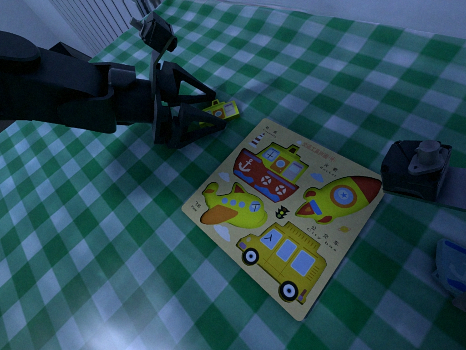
From the image, the width of the wooden puzzle board located at (252, 213) is estimated at 18 cm.
The camera is separated from the wooden puzzle board located at (252, 213) by 25 cm.
